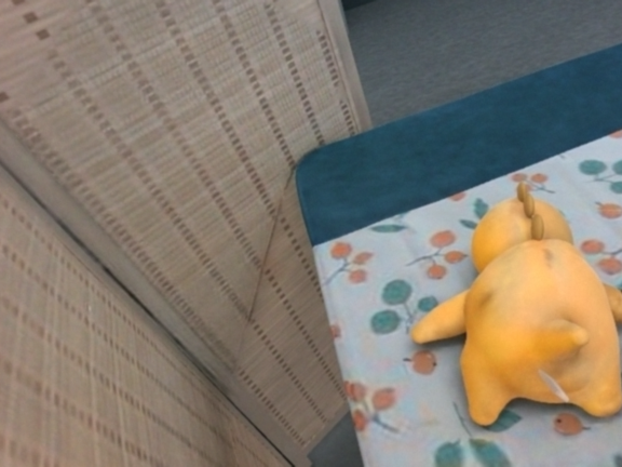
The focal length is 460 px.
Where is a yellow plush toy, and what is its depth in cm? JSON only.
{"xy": [560, 319], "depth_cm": 31.9}
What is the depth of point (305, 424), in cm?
102.9
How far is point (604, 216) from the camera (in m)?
0.509
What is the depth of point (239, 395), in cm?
84.4
